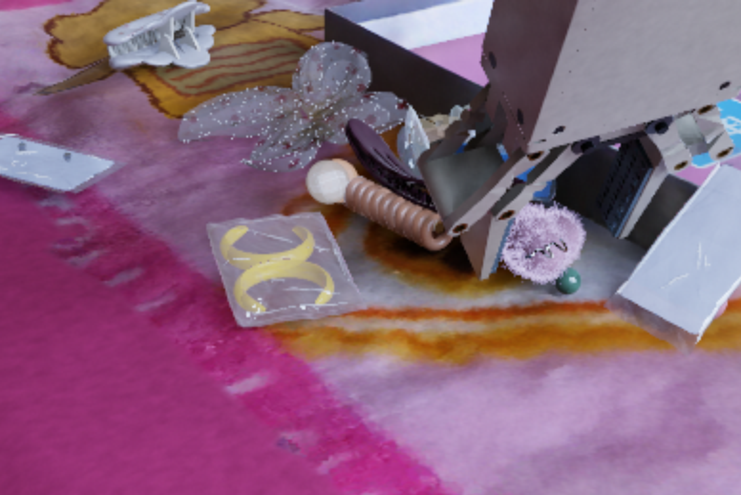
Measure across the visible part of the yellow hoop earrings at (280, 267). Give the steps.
Real size ≈ 5.1 cm
Edge pixels: (221, 278), (341, 256)
Size in pixels = √((341 − 221)² + (278 − 256)²) = 122 px
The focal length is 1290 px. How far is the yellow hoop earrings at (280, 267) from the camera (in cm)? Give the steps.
Depth = focal length × real size / size in pixels = 1290 × 5.1 / 122 = 53.9 cm
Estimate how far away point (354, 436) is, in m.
0.450
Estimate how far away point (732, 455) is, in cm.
44.1
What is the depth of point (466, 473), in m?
0.433
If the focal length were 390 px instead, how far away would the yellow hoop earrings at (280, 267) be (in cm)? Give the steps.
Depth = focal length × real size / size in pixels = 390 × 5.1 / 122 = 16.3 cm
